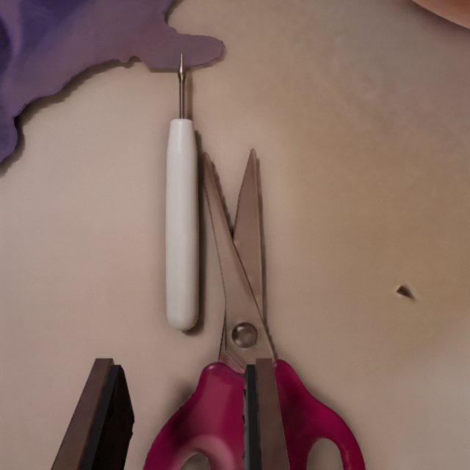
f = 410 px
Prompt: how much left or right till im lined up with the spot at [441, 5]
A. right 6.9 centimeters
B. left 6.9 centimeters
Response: A

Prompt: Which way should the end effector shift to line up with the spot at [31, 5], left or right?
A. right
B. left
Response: B

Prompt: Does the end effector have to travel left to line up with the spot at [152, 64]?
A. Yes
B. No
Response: A

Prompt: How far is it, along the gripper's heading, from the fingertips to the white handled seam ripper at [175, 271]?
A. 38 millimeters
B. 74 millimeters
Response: A

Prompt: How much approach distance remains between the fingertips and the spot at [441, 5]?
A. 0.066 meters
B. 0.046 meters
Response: A

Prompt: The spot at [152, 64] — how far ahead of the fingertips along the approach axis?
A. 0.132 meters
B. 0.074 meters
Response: B

